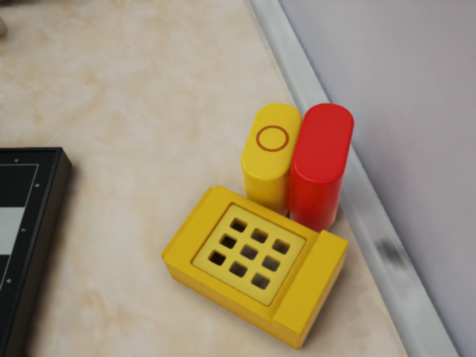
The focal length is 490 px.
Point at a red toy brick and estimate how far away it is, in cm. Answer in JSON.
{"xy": [310, 184], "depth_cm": 29.1}
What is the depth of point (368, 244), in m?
0.353
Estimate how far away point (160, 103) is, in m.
0.418
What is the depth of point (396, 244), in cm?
35.1
